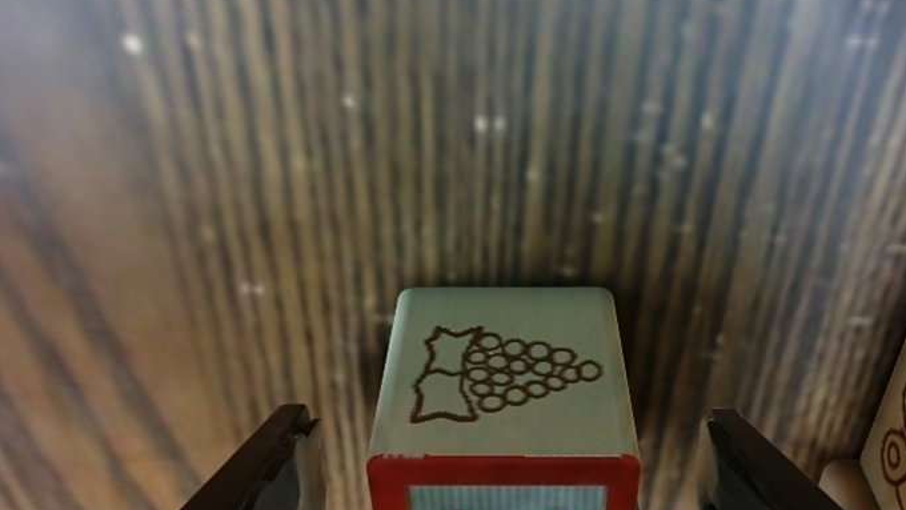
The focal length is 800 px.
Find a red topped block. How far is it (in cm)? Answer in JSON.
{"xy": [484, 473], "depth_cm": 8.6}
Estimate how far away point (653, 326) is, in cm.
11.5
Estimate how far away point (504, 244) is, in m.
0.107
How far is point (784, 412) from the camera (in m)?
0.124
